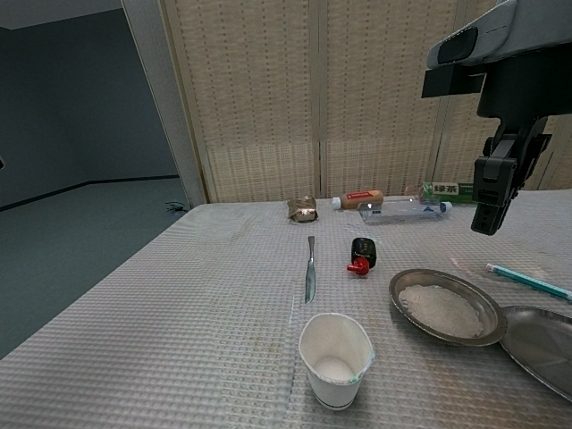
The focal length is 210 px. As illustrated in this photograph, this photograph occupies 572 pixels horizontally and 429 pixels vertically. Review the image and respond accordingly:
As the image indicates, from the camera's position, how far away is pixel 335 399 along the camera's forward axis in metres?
0.211

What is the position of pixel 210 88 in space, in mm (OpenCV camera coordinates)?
(-258, -432, 707)

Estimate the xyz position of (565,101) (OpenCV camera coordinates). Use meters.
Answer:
(0.217, -0.088, 0.161)

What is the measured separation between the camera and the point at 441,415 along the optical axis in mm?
217

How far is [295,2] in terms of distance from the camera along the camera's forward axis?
635 mm

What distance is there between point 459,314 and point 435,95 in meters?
0.297

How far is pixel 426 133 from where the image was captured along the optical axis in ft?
2.652

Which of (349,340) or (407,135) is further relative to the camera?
(407,135)

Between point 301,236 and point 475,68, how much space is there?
0.440 m

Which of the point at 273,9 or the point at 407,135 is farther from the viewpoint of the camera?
the point at 407,135

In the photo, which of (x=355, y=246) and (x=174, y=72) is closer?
(x=355, y=246)

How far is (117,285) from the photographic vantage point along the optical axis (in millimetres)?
454

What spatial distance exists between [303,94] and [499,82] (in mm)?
650

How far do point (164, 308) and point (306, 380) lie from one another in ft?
0.924

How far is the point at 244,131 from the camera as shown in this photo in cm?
77.4

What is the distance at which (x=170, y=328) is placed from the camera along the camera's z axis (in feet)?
1.126

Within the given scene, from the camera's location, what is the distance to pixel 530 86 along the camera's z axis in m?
0.167
